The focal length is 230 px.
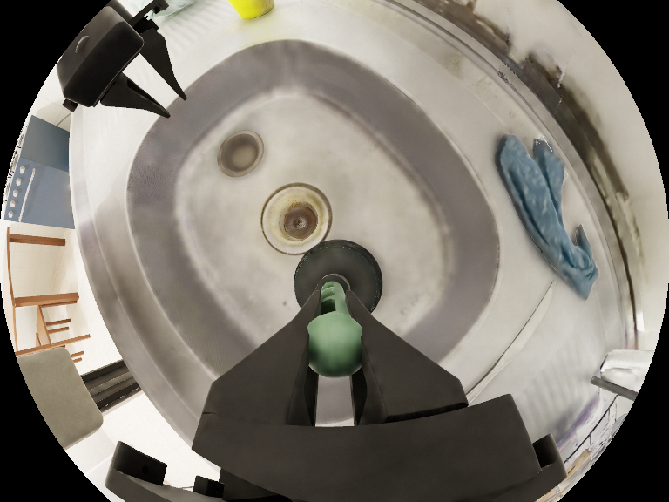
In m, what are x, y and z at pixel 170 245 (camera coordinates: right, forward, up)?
(-0.212, 0.246, 0.007)

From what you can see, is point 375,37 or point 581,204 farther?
point 375,37

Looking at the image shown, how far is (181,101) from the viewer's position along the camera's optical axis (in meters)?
0.202

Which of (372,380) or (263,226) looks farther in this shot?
(263,226)

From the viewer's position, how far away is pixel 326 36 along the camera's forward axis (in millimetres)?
180

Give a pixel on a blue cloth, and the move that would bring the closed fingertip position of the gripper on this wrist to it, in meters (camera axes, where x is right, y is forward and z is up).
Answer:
[512, 159], offset (0.161, 0.038, 0.108)

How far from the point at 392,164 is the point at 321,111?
0.123 m

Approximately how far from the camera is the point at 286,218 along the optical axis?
12.46 inches

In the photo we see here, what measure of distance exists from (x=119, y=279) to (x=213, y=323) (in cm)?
13.2

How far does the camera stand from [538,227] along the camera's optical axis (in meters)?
0.148

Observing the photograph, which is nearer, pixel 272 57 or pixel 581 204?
pixel 581 204

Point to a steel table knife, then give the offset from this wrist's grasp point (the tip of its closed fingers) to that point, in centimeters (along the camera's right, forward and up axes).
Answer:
(523,335), offset (17.5, 3.9, -5.3)

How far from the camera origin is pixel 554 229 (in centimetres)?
13.9

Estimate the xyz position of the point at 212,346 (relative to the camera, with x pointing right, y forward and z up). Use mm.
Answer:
(-127, 205, -100)

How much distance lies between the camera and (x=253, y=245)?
286 mm

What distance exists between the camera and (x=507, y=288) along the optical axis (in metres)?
0.159

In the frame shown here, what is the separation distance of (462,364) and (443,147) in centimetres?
19.4

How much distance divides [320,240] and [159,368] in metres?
0.247

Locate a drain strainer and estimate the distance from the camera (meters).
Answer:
(239, 150), 0.286 meters

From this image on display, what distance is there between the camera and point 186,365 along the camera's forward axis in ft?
0.579
